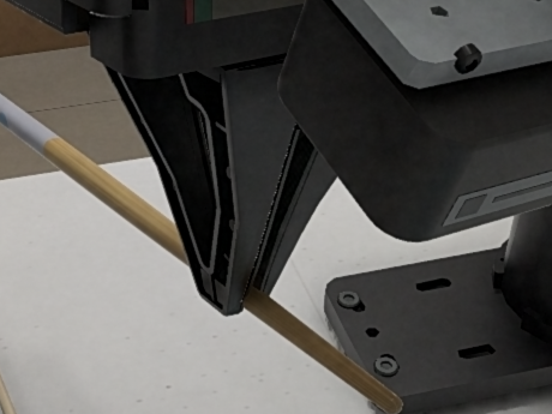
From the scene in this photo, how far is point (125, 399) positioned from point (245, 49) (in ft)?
0.835

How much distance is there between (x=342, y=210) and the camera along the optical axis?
0.551 meters

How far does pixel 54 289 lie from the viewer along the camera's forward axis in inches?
19.60

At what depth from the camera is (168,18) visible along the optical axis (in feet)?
0.696

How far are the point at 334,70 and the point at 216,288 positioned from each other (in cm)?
11.2

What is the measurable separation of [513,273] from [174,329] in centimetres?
13.8

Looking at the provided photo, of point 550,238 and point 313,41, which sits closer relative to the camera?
point 313,41

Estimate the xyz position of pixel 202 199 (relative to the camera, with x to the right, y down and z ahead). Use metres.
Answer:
(-0.018, -0.002, 0.287)

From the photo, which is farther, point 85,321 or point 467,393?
point 85,321

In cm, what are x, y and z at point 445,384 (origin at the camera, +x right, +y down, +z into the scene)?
(6.3, 6.7, 44.8)

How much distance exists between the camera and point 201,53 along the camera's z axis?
0.719ft

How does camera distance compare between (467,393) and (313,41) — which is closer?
(313,41)

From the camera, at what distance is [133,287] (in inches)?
19.75

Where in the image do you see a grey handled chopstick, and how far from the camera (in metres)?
[127,209], 0.327 metres

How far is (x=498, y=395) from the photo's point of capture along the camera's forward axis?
1.520 ft

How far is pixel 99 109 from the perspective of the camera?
81.48 inches

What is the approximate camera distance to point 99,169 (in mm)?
347
